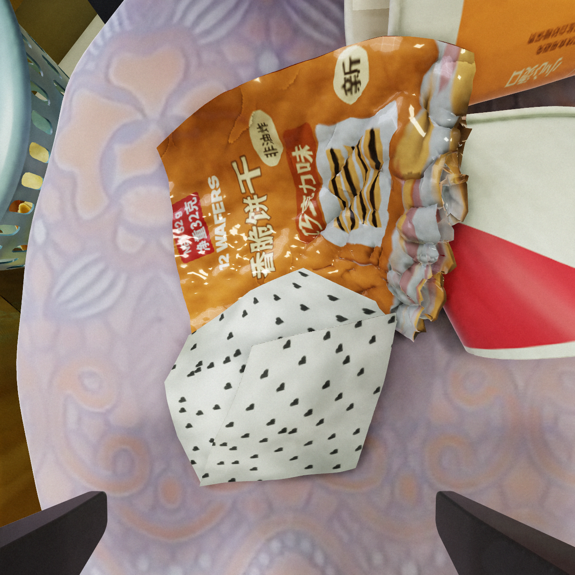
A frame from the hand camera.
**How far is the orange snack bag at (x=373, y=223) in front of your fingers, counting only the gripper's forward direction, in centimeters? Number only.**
2.4

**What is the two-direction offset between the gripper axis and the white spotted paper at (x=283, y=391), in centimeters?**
0.3 right, then 2.1 up

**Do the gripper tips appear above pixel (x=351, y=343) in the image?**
no

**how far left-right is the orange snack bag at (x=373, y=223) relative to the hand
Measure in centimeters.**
3.3 right

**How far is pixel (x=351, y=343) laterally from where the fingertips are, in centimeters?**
2.7 right

